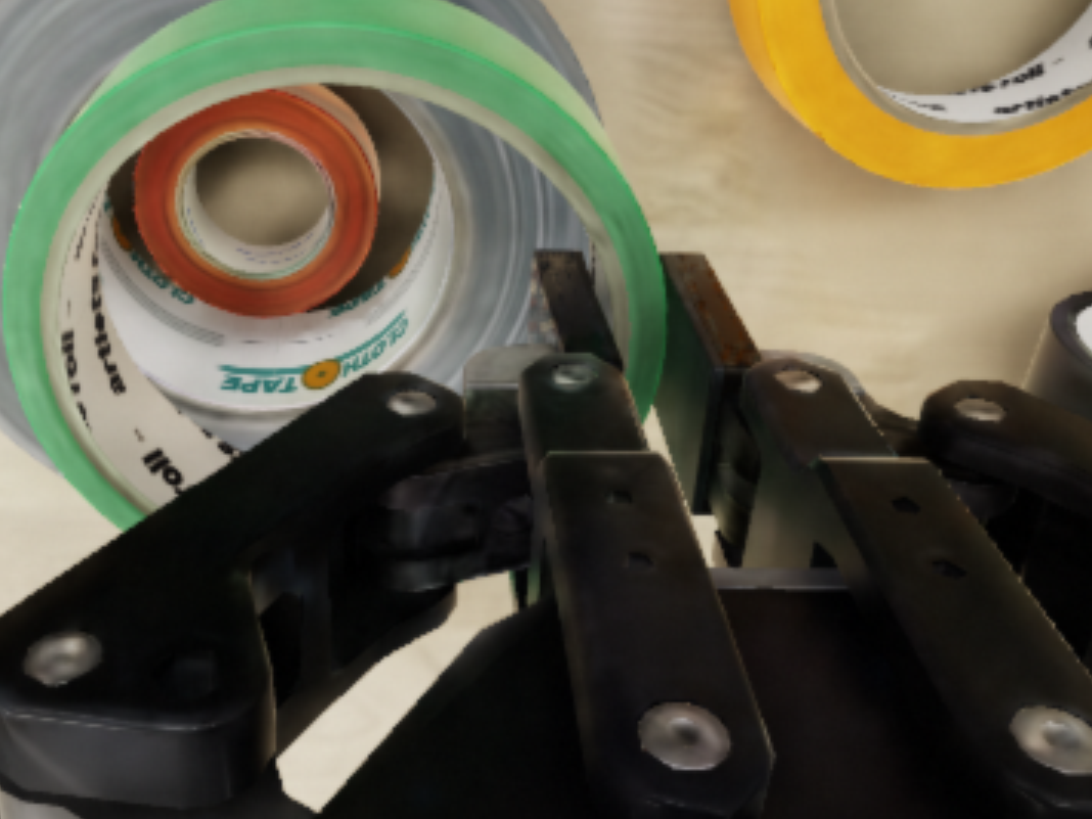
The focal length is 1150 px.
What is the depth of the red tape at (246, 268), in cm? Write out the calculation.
Actual size ≈ 5.4 cm
Edge pixels: (145, 245), (376, 168)
Size in the image = sqrt((376 - 145)^2 + (245 - 168)^2) = 243 px
Depth = focal length * actual size / size in the image = 1150 * 5.4 / 243 = 25.6 cm
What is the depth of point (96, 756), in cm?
8.3
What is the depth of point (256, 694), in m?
0.084
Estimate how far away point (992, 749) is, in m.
0.076
